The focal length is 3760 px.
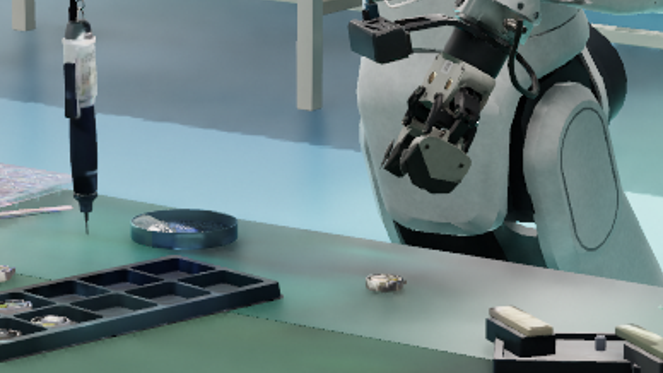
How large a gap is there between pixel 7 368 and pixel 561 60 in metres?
0.76

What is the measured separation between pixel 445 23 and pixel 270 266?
0.39 metres

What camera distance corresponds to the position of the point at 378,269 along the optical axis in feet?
12.19

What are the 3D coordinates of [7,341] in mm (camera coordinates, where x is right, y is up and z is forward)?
(-290, -139, 3379)

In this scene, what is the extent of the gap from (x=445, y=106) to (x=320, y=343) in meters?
0.25

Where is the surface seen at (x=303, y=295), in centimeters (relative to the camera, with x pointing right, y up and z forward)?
(-2.7, -10.4, 361.3)

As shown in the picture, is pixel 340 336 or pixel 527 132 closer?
pixel 340 336

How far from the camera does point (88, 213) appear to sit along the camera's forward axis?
3.84m

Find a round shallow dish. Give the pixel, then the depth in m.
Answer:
(200, 223), 3.879 m

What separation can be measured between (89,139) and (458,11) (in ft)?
1.63

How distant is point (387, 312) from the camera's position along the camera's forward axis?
11.648ft

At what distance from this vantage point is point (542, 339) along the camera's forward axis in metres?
3.36

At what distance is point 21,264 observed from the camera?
372.9cm

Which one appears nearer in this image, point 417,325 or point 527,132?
point 417,325

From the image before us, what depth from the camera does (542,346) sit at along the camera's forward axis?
3359 millimetres

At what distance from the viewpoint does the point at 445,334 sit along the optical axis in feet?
11.39

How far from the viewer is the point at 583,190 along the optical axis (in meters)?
3.87

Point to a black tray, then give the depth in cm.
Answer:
(202, 288), 357.3 cm

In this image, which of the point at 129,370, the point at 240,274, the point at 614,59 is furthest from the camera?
the point at 614,59
